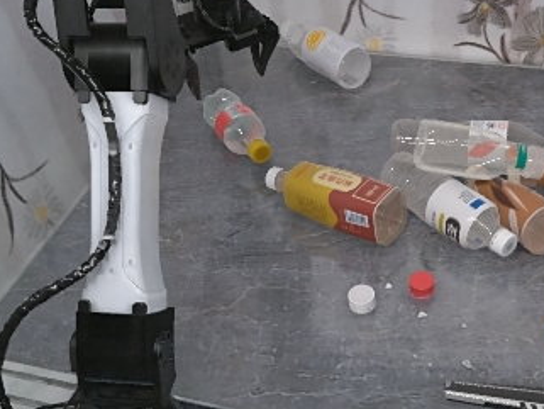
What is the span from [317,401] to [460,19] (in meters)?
0.728

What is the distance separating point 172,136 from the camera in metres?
1.173

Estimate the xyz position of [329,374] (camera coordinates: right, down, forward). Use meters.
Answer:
(0.066, 0.184, 0.786)

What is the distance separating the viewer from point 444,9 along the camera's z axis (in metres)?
1.218

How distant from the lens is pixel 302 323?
84.7cm

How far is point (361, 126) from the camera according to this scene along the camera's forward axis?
1118 mm

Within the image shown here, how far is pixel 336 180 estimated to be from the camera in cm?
92.4

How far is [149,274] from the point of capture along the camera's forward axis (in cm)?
70.0

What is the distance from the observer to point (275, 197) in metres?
1.025

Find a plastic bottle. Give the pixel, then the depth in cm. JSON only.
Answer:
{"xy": [363, 204], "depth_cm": 88.5}

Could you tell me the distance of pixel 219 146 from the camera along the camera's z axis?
1134 millimetres

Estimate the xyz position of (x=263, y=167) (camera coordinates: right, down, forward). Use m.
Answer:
(-0.003, -0.049, 1.080)
